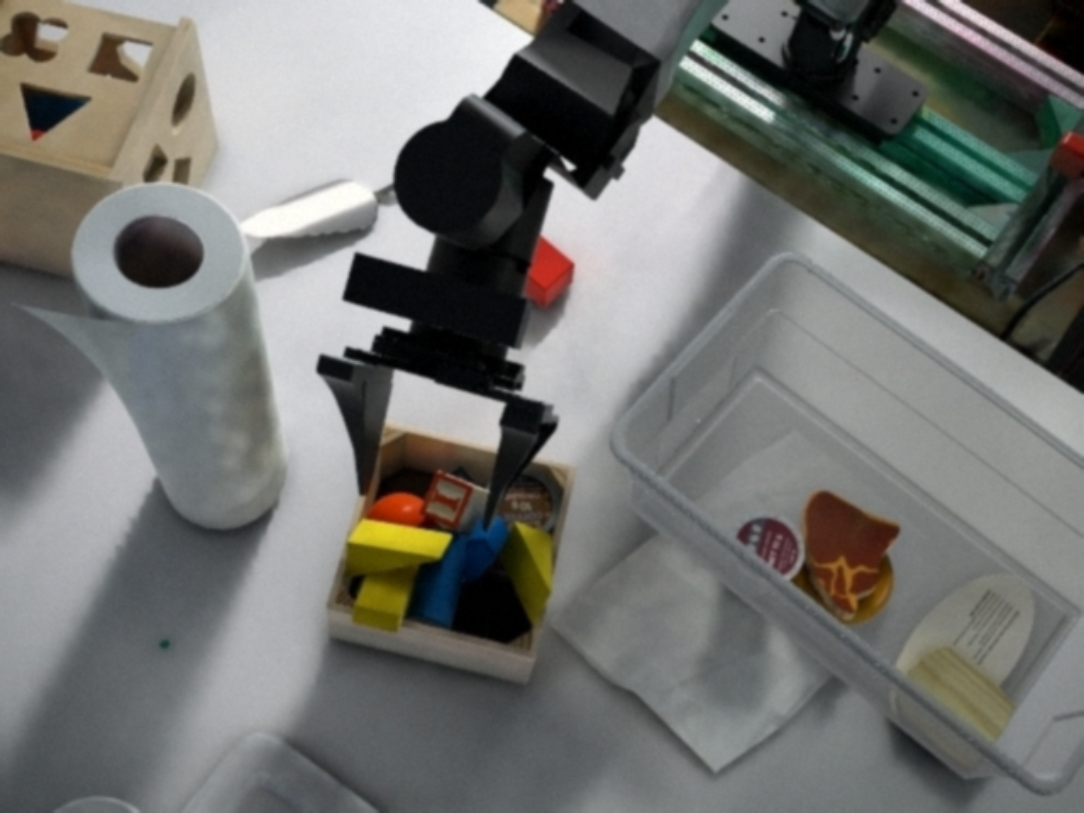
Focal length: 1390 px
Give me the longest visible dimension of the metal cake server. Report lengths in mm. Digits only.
104
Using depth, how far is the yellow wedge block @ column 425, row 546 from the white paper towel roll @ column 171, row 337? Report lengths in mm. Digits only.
234
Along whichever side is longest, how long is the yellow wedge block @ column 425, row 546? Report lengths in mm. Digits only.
60
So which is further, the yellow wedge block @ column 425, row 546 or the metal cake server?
metal cake server
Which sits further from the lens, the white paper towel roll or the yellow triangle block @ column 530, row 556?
yellow triangle block
